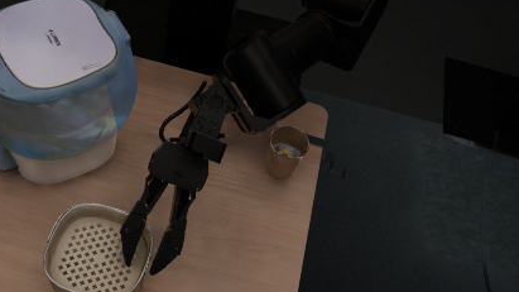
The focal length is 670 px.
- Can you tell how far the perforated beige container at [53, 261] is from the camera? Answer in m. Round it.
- The perforated beige container at [53, 261] lies at roughly 0.97 meters from the camera.
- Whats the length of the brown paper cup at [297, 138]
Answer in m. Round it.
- The length of the brown paper cup at [297, 138] is about 0.10 meters.
